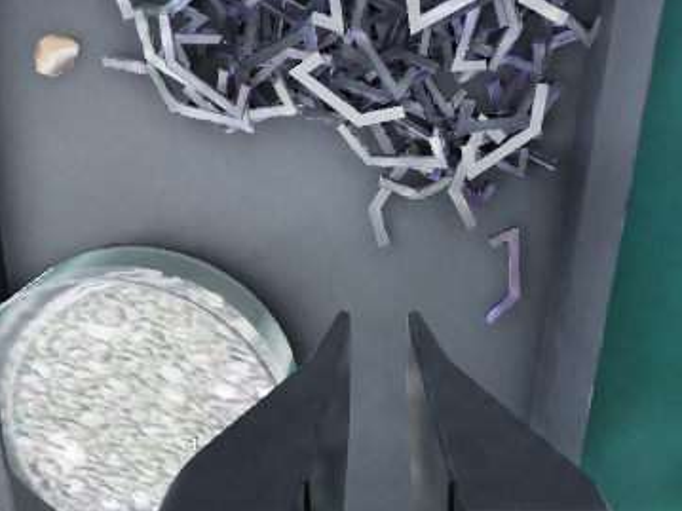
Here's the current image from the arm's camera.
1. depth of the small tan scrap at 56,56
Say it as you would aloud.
nine inches
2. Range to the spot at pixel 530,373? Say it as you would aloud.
ten inches
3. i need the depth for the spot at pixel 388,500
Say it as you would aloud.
eleven inches
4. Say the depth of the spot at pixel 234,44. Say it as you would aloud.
eight inches
